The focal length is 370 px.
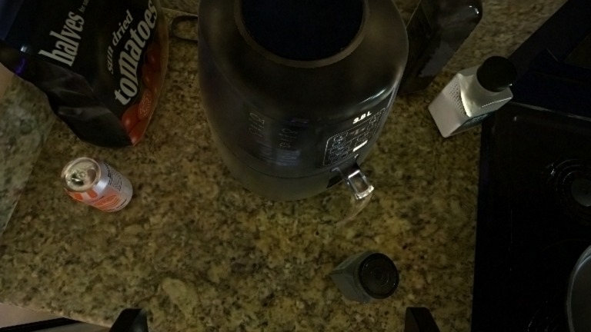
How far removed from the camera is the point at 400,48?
386mm

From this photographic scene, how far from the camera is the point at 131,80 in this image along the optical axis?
0.57 metres

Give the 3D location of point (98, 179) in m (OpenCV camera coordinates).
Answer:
(-0.282, 0.019, 0.523)

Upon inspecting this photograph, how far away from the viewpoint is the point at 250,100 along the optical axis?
0.37 metres

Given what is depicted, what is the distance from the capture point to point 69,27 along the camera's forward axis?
45.2 centimetres

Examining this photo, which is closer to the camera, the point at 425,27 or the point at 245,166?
the point at 245,166

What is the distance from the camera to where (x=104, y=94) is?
19.89 inches

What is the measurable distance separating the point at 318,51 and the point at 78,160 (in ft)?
1.29

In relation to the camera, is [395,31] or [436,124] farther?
[436,124]

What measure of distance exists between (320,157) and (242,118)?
0.349 feet

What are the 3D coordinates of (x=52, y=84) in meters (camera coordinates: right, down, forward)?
(-0.319, -0.107, 0.480)

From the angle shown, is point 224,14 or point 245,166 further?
point 245,166

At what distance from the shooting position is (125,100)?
56.0 centimetres

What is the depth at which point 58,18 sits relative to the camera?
444 mm

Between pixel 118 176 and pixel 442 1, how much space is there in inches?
21.85

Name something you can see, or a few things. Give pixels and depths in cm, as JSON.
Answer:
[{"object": "air fryer", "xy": [340, 172], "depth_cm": 50.2}, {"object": "bottle", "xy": [376, 270], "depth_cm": 45.9}, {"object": "small white container", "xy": [461, 91], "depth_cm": 61.3}]

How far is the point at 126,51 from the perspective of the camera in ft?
1.86

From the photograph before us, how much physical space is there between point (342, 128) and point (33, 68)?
0.40 metres
